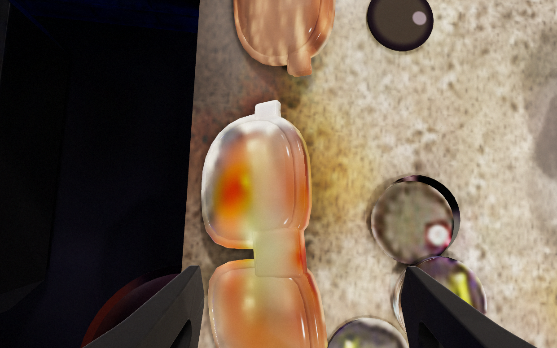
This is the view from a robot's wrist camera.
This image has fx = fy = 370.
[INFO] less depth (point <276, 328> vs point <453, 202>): Point <276, 328>.
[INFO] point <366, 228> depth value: 6.8 inches.
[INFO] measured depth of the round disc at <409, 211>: 6.7 inches.
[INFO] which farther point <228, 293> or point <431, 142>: Point <431, 142>.
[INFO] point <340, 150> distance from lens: 6.9 inches.
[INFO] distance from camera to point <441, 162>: 7.1 inches.
